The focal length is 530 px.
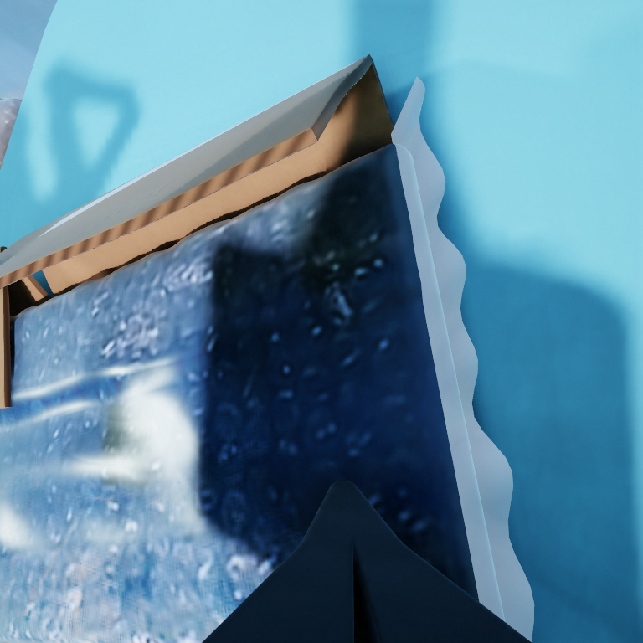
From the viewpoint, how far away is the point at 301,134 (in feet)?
0.302

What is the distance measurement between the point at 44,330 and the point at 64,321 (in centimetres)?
1.2

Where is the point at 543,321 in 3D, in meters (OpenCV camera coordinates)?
(0.052, 0.000, 0.123)

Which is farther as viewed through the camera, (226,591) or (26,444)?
(26,444)

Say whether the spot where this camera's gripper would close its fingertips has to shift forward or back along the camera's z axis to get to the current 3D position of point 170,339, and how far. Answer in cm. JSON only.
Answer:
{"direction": "forward", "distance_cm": 5.2}

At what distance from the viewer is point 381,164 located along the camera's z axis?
133 millimetres

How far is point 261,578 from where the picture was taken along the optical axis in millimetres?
133

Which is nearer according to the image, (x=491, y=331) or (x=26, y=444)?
(x=491, y=331)

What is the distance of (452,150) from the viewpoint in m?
0.143

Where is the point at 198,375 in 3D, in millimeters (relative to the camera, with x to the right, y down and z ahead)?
(-37, 16, 157)

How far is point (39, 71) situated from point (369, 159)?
230 mm

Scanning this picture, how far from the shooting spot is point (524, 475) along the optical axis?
120 millimetres

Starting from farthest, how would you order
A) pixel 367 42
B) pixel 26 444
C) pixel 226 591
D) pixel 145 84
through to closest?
1. pixel 145 84
2. pixel 26 444
3. pixel 367 42
4. pixel 226 591

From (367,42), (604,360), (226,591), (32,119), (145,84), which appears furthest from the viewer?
(32,119)

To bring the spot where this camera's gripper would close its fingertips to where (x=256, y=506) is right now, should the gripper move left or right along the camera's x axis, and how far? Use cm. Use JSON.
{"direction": "left", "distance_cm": 2.2}

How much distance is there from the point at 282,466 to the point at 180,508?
39mm

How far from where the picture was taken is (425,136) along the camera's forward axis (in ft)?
0.485

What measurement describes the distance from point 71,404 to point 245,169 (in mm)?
130

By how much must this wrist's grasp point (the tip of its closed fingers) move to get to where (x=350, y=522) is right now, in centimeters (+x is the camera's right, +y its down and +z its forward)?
(0.0, -0.7, -2.8)

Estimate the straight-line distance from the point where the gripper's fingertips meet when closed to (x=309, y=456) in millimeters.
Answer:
21

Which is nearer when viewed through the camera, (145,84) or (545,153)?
(545,153)

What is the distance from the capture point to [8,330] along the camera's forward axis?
21.0 cm

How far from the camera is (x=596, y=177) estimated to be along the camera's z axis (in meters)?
0.122

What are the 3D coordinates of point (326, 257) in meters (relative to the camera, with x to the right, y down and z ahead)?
(0.001, -0.017, 0.138)

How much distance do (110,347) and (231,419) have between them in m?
0.059

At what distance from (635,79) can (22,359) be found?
0.219m

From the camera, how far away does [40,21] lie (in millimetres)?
454
